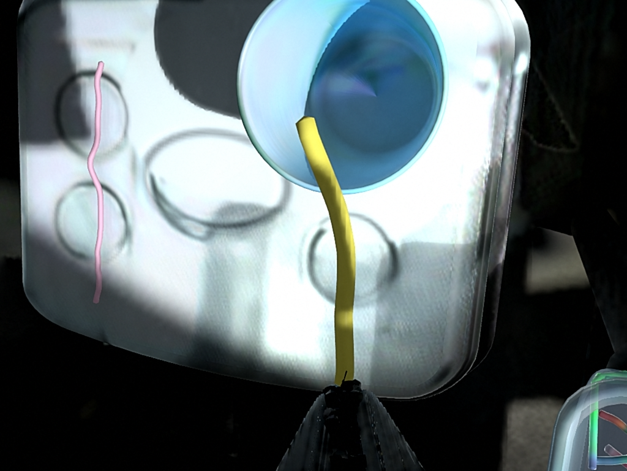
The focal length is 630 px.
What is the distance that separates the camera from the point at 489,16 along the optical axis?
0.282 meters

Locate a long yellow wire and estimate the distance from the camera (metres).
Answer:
(327, 183), 0.093 metres

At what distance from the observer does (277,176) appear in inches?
12.42

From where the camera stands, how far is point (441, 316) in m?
0.306

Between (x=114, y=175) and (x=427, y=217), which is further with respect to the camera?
(x=114, y=175)

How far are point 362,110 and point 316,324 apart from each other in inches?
4.36

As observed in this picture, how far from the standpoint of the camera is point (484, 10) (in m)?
0.281

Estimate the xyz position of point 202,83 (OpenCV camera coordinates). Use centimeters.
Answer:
(-5.6, -7.6, 31.6)

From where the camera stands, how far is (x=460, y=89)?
28.6 centimetres

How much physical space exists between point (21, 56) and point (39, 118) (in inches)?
1.34

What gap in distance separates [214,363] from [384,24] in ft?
0.642

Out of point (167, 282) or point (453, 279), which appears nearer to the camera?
point (453, 279)

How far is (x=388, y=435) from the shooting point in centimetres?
7.6

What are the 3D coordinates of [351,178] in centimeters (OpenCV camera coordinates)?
(1.4, -2.2, 23.6)

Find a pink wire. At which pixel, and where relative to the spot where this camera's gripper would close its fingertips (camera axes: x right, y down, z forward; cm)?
(98,294), offset (-12.5, 0.4, 25.1)

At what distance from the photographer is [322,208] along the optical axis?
31.2 cm

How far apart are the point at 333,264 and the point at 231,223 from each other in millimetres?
57

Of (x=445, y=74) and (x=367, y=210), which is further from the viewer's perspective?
(x=367, y=210)

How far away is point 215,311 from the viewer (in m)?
0.337
